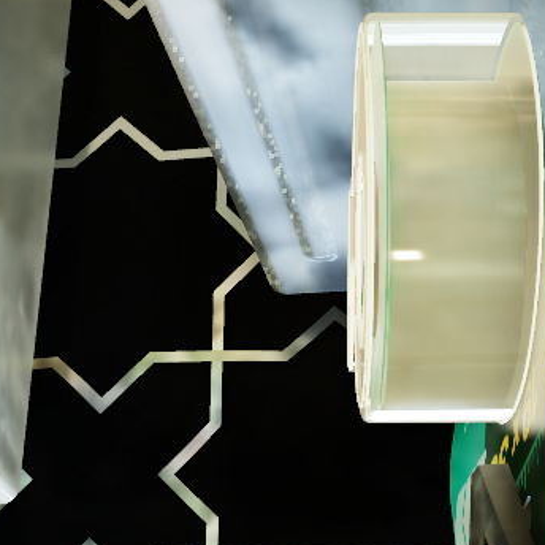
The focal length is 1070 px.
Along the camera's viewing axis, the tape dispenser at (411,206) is 14.5 cm out.
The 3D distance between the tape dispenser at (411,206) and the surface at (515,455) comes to 4.1 cm.
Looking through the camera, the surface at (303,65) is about 24.0 cm away.
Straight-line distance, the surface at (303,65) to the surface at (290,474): 25.2 cm.
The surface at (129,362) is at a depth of 49.2 cm.
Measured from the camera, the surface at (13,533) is 46.4 cm away.
